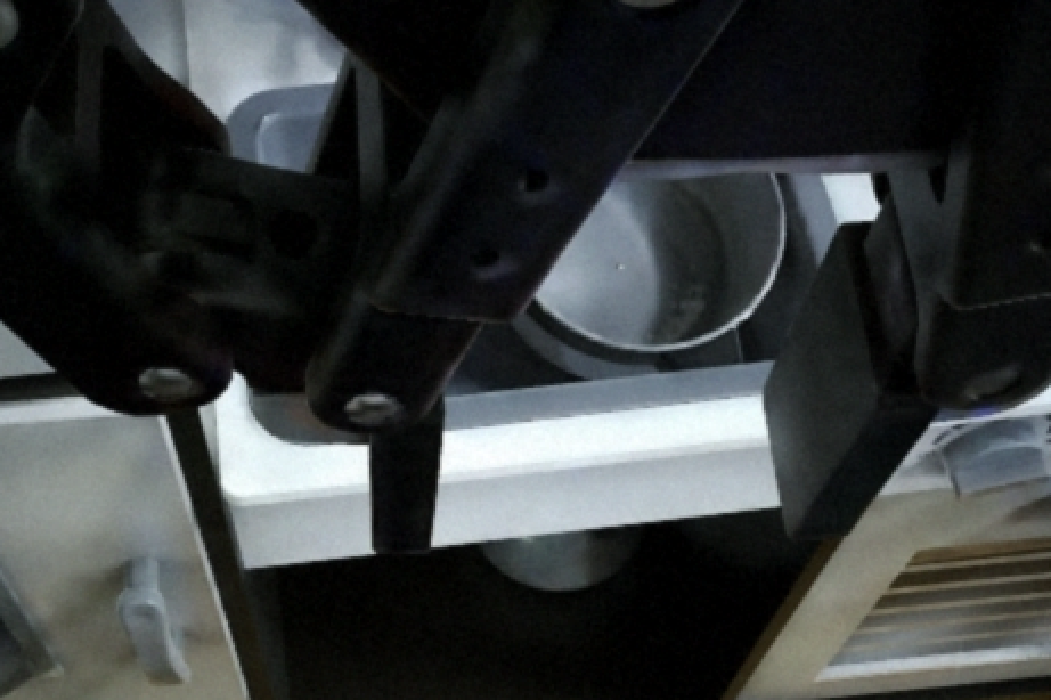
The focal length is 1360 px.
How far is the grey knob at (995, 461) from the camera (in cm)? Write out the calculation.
True size ≈ 3.1 cm
Endpoints: (987, 424), (1002, 491)
Size in the image = √((1002 − 987)² + (491 − 424)²) = 69 px
Distance from the camera = focal length × true size / size in the image = 1360 × 3.1 / 69 = 61.1 cm
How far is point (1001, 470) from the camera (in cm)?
58.6
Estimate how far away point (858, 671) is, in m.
0.887
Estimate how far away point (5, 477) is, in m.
0.501
